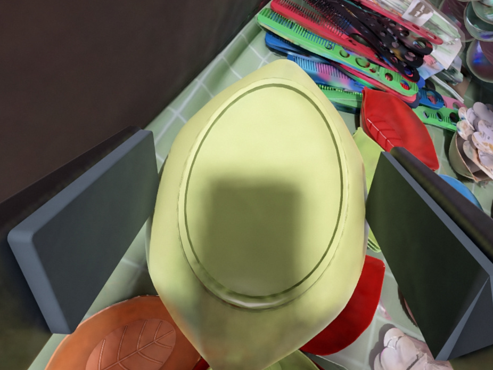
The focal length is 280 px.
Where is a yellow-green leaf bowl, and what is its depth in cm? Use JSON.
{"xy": [262, 290], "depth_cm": 6.3}
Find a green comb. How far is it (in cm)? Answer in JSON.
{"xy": [315, 48], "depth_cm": 31.6}
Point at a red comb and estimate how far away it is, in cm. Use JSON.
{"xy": [362, 77], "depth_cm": 32.5}
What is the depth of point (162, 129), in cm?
23.8
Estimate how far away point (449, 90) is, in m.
0.383
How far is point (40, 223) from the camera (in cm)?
3.8
